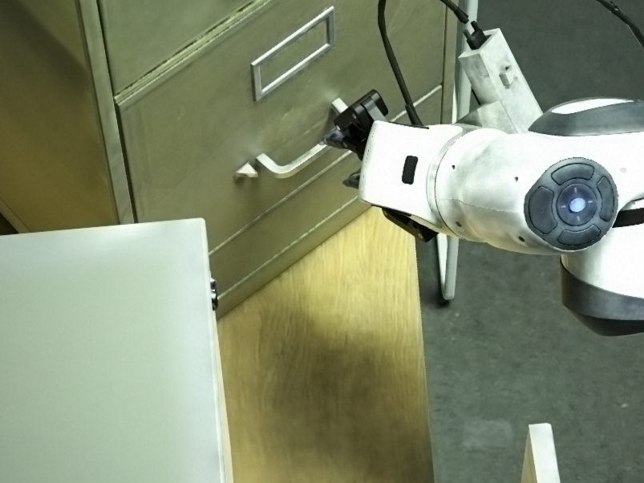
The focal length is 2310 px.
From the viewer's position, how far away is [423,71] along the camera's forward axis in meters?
2.118

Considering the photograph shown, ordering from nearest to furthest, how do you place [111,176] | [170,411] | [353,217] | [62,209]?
[170,411], [111,176], [62,209], [353,217]

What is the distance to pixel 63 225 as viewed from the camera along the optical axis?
207.4cm

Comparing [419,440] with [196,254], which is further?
[419,440]

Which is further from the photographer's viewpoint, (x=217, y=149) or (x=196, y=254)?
(x=217, y=149)

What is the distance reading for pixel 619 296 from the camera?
5.737 feet

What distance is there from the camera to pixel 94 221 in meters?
1.982

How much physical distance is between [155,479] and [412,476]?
2.537ft

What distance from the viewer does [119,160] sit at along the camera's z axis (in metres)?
1.851

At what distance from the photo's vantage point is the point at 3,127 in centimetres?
204.2

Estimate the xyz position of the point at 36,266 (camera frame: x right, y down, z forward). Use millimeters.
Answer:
(-176, 16, 1423)

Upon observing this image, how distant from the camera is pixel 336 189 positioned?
2.162 m

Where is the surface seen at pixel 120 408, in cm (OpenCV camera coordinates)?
(-11.9, 9.9, 137.2)

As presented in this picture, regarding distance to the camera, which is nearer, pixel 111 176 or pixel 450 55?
pixel 111 176

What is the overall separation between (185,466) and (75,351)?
0.103 metres

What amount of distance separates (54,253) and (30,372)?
84 millimetres

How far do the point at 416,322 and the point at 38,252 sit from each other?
79.7 centimetres

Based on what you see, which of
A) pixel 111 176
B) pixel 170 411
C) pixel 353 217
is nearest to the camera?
pixel 170 411

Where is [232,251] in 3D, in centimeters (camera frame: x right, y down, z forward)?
(-8.1, 0.9, 210.4)

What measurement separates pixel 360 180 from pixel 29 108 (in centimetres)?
32.4

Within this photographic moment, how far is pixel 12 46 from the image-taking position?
1865 mm

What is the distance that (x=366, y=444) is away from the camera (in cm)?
211.4

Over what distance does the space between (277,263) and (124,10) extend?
52.7cm
